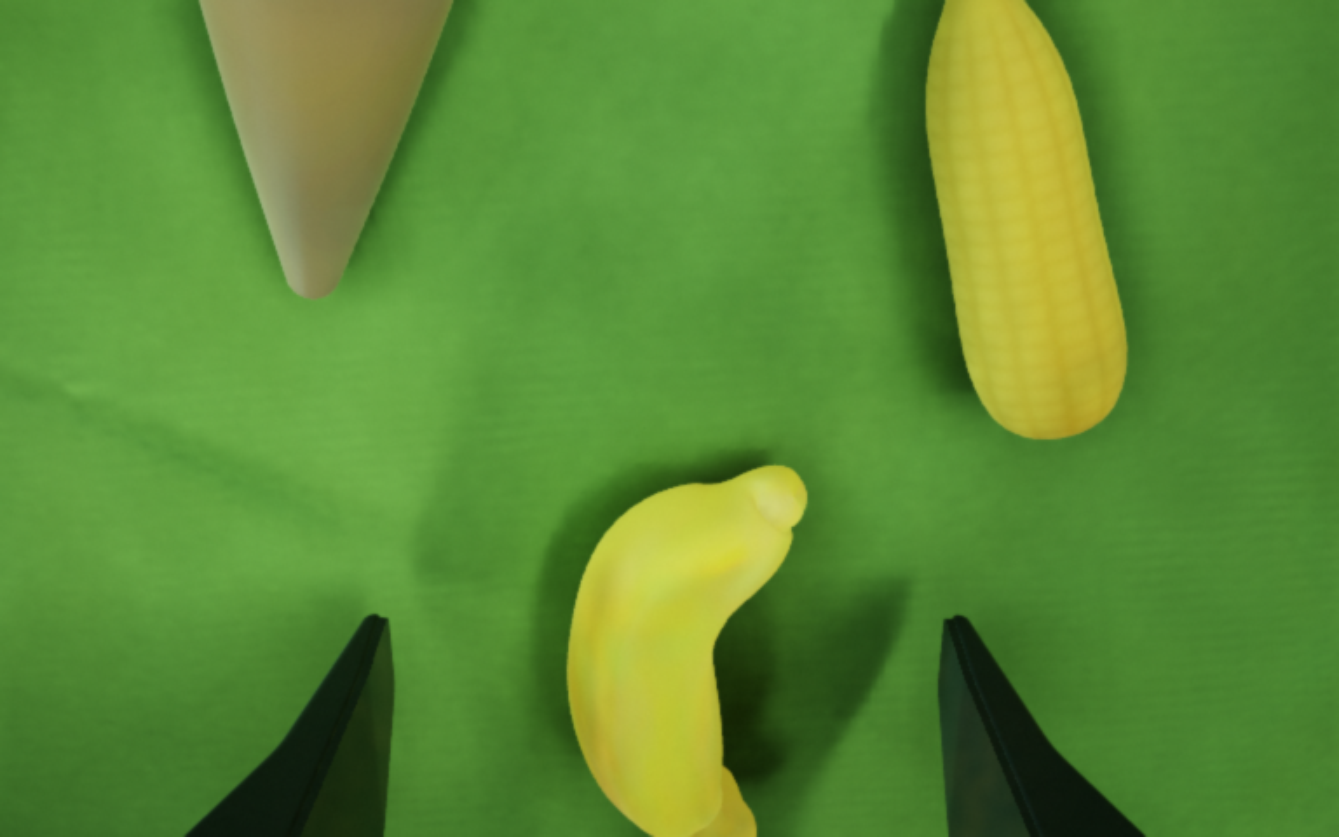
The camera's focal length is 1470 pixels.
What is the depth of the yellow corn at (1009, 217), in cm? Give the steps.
Actual size ≈ 1.6 cm
Edge pixels: (943, 229), (1096, 203)
Apparent size = √((1096 − 943)² + (229 − 203)²) = 155 px
Distance from the camera = focal length × actual size / apparent size = 1470 × 1.6 / 155 = 15.2 cm
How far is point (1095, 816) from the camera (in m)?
0.153
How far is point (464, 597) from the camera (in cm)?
20.1
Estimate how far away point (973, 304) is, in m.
0.162
